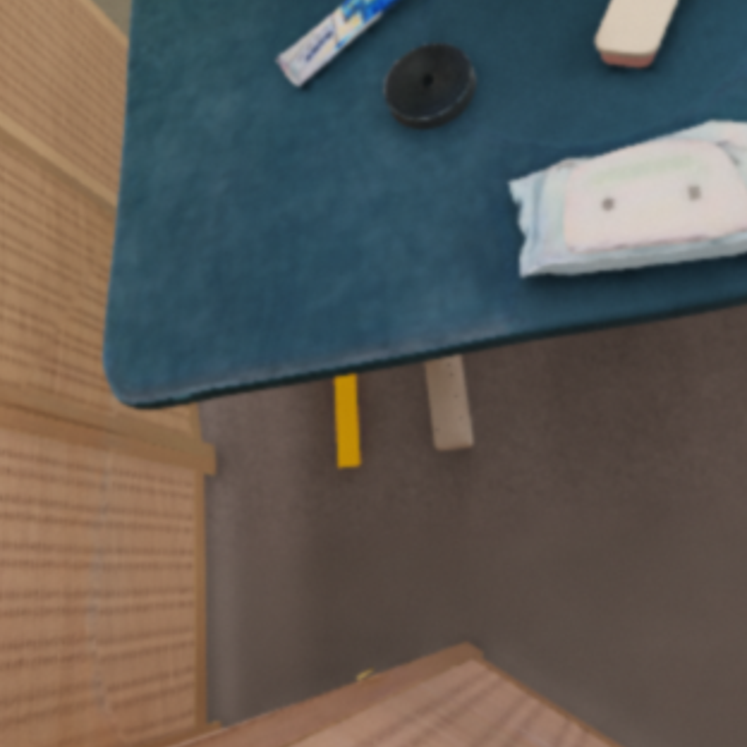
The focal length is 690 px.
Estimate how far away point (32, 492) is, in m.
0.991
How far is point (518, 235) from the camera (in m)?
0.580
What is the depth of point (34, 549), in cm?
97.2
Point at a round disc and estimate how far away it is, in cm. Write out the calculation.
Location: (446, 84)
Edge pixels: (388, 107), (471, 66)
Span in the image = √((471 - 388)² + (107 - 66)²) = 93 px
Actual span ≈ 8.4 cm
Depth = focal length · actual span / span in the image = 690 · 8.4 / 93 = 62.3 cm
